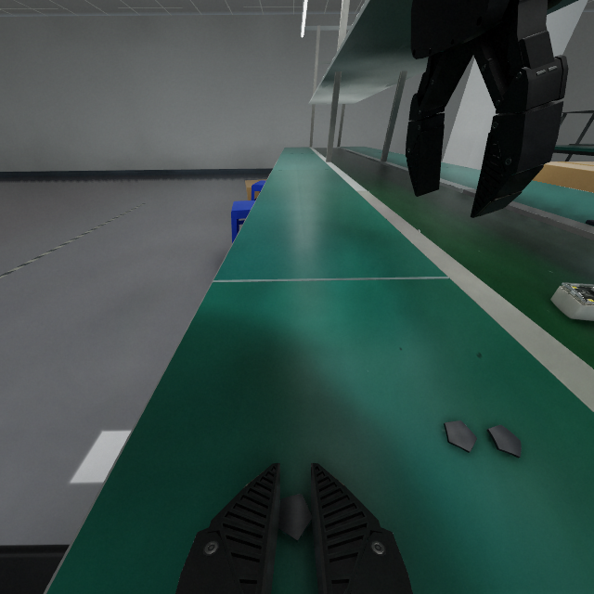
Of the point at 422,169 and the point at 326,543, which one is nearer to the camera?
the point at 326,543

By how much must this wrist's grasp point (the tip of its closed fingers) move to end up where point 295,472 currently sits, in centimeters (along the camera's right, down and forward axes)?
(0.0, 0.3, 1.6)

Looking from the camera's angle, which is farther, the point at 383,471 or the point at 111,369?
the point at 111,369

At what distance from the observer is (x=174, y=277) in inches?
69.10

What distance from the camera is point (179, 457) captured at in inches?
6.01

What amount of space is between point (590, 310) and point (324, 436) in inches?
13.57

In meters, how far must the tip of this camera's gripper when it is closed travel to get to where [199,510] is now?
0.057

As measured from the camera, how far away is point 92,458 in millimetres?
777

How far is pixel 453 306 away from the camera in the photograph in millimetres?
280

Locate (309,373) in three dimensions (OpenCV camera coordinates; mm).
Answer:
(11, 69, 205)

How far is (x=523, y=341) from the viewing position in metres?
0.233

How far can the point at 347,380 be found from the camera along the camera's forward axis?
19.9 centimetres

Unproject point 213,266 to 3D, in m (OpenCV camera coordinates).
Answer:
(-0.685, -0.249, 1.883)

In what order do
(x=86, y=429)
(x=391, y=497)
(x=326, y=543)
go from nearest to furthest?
1. (x=326, y=543)
2. (x=391, y=497)
3. (x=86, y=429)

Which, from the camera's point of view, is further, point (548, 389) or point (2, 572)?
point (2, 572)

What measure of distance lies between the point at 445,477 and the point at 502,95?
251 millimetres

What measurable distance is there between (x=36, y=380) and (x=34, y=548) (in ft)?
3.177

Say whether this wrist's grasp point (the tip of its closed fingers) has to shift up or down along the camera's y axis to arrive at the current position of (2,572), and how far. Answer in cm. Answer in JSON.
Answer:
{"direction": "down", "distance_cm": 33.3}

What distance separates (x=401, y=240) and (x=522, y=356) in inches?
11.27

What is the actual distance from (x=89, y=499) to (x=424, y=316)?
3.490 feet

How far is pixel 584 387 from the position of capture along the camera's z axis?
191 mm

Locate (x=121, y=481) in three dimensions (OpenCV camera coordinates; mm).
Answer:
(-110, 115, 142)

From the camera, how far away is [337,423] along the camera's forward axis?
169 millimetres

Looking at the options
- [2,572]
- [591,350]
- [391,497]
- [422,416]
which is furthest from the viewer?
[2,572]

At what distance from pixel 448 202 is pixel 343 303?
68.5 centimetres

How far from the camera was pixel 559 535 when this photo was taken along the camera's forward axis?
0.399 ft

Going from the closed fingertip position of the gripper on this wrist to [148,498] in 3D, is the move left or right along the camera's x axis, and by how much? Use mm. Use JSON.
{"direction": "left", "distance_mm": 88}
